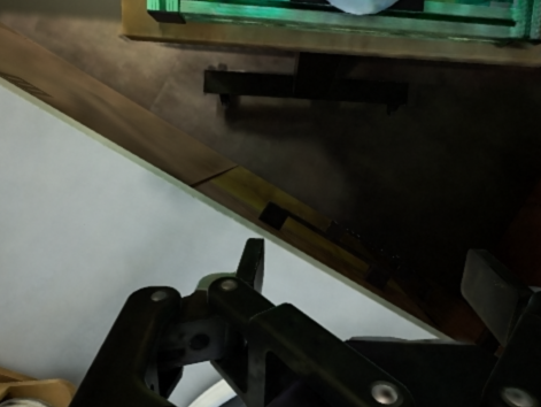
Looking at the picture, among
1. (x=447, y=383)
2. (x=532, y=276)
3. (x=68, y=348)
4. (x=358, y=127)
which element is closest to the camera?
(x=447, y=383)

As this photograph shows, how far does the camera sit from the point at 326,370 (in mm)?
75

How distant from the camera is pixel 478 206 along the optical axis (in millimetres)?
1293

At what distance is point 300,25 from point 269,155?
791 mm

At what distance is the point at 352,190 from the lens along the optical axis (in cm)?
129.2

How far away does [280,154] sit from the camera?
1.279 metres

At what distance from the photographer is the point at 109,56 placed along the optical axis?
1.244 metres

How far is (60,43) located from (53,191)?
1.030 meters

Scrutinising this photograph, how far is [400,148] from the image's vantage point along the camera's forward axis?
49.95 inches

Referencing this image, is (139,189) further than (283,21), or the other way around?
(283,21)

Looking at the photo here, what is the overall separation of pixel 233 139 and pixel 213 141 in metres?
0.069

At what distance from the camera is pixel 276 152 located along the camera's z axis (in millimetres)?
1278

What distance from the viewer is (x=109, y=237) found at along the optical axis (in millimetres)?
440

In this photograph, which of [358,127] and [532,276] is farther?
[358,127]

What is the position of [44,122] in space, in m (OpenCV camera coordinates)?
(-0.237, -0.086, 0.423)

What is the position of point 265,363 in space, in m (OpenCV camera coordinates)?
(-0.001, 0.039, 0.091)

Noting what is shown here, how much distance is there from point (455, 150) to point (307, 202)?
1.827 ft

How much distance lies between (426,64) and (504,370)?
134.8 cm

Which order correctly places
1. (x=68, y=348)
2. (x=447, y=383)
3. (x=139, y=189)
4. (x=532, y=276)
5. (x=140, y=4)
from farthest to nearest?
(x=532, y=276) → (x=140, y=4) → (x=68, y=348) → (x=139, y=189) → (x=447, y=383)

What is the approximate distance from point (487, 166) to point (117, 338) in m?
1.443

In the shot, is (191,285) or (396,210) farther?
(396,210)

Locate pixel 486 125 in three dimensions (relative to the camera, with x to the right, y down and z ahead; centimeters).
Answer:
(76.2, -27.4, 125.2)

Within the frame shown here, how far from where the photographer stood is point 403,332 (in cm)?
45.3
